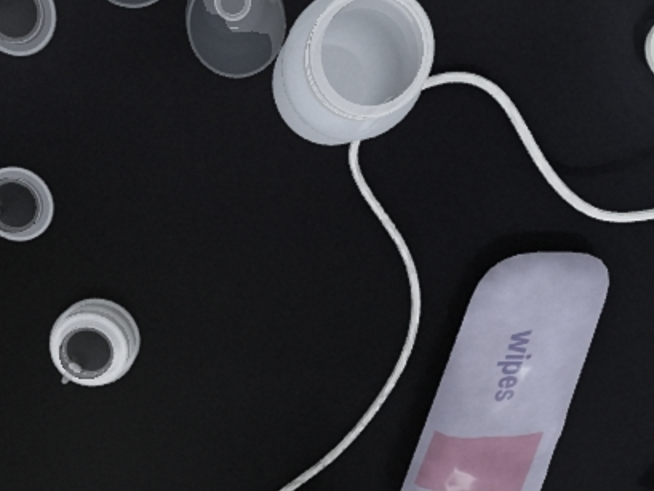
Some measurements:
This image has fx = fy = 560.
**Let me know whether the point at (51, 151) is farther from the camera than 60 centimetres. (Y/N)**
N

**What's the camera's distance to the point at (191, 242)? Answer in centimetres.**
Around 27.6 centimetres.

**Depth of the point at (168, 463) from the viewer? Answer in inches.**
11.6 inches, roughly.

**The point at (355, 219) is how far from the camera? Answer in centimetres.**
About 28.5 centimetres from the camera.

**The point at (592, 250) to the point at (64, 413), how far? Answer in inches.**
Somewhere around 11.4 inches.

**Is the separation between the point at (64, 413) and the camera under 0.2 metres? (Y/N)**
N

